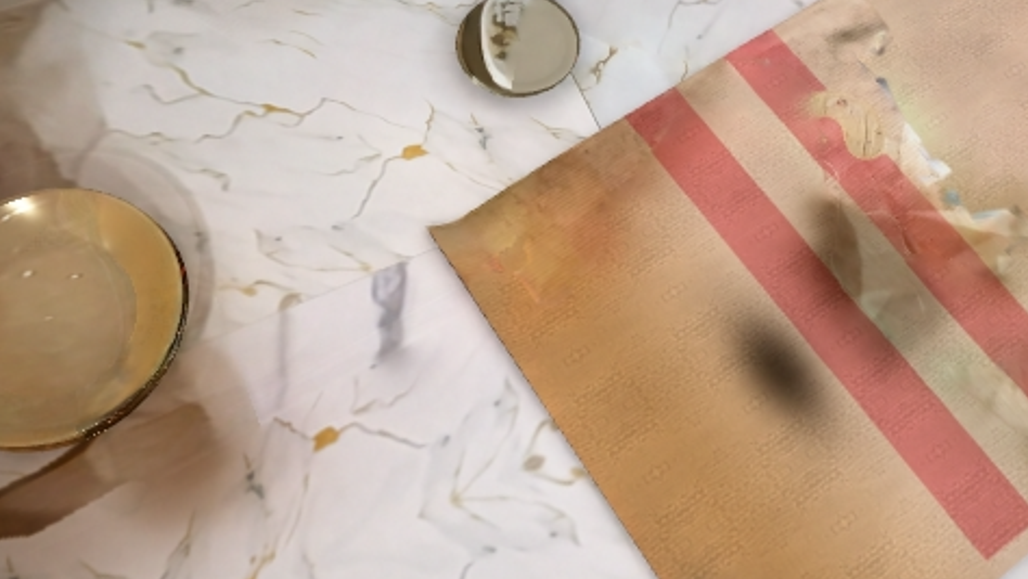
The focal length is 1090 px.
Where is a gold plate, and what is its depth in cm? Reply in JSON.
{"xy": [29, 274], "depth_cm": 129.7}
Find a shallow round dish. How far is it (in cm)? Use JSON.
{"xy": [530, 42], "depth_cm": 147.5}
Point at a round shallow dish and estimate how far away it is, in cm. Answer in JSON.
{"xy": [471, 20], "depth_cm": 150.6}
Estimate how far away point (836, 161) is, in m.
1.474
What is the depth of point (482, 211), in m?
1.421
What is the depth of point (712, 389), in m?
1.340
